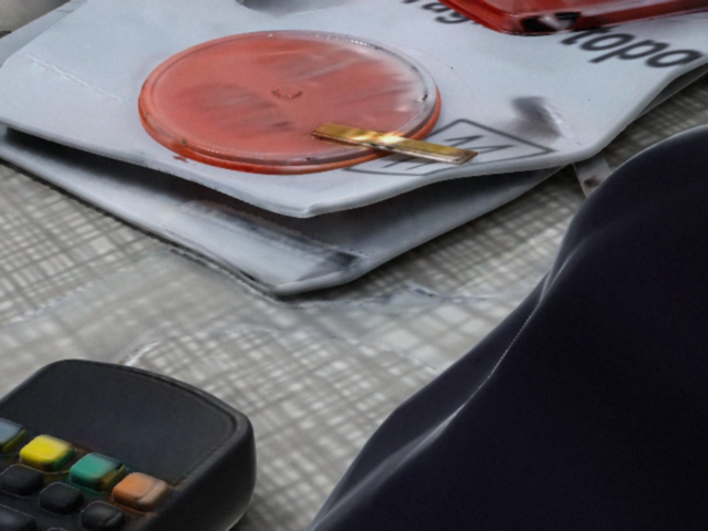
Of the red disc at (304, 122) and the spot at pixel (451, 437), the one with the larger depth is the red disc at (304, 122).
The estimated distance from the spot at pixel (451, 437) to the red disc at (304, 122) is 228 millimetres.
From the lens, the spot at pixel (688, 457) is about 198 millimetres away.
